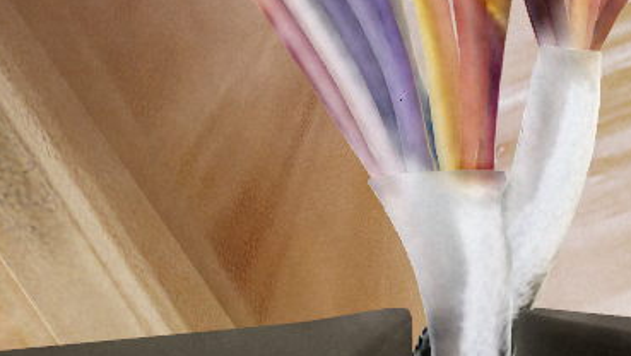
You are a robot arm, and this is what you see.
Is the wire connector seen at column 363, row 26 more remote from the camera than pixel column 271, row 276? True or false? False
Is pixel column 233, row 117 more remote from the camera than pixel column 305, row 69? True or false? True
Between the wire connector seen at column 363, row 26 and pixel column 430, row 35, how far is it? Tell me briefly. Best guess: 0.005 meters.
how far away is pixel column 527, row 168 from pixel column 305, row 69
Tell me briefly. About 0.019 meters apart.
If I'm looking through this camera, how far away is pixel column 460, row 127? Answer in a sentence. It's 0.089 meters away.
